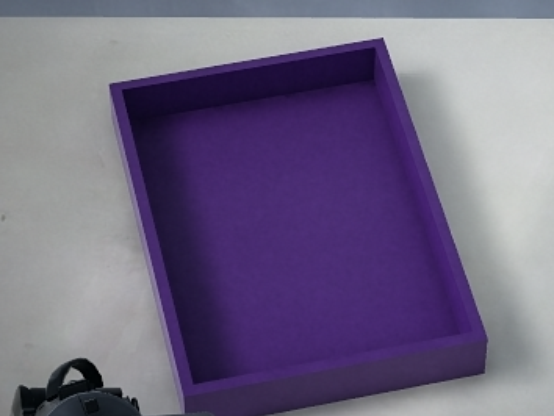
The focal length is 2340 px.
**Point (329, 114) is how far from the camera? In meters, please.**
1.70 meters

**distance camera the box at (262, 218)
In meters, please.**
1.64 meters

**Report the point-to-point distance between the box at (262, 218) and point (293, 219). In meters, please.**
0.02 meters

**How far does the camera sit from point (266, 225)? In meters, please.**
1.63 meters

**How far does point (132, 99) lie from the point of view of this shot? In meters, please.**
1.68 meters

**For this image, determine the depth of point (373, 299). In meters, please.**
1.59 meters

